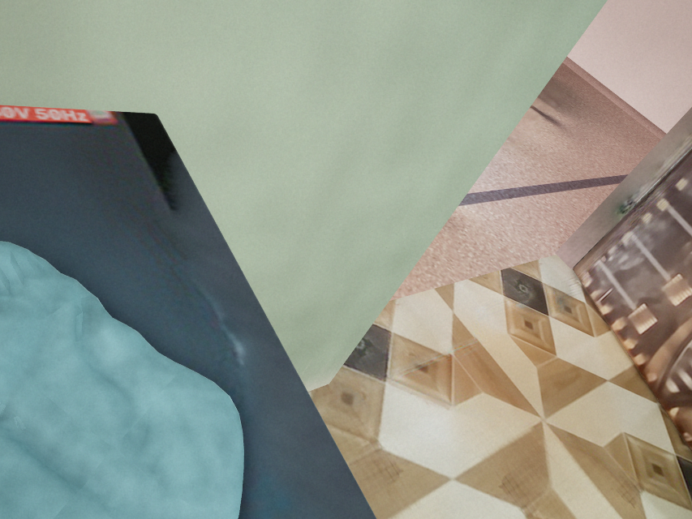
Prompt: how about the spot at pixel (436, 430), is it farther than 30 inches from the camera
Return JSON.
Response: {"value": true}

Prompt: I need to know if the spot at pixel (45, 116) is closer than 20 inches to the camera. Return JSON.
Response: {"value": true}

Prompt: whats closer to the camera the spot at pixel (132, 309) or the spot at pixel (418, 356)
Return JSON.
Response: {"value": "spot at pixel (132, 309)"}

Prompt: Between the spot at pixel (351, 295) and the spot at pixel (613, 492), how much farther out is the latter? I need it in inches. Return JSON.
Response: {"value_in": 13.7}

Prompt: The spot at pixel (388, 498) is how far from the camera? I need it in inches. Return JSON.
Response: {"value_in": 35.2}

